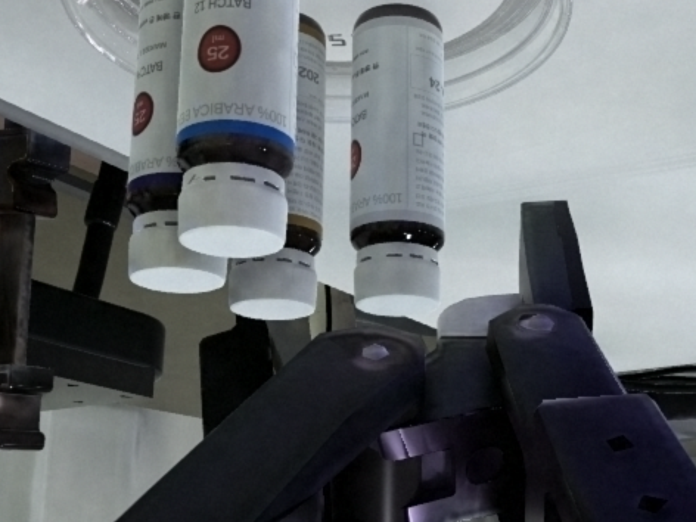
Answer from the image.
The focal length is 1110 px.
left or right from the jaws to the white bottle at pixel (242, 39): left
closest to end effector among the point at (485, 157) and the point at (230, 279): the point at (230, 279)
the white bottle at pixel (242, 39) z-depth: 224 millimeters
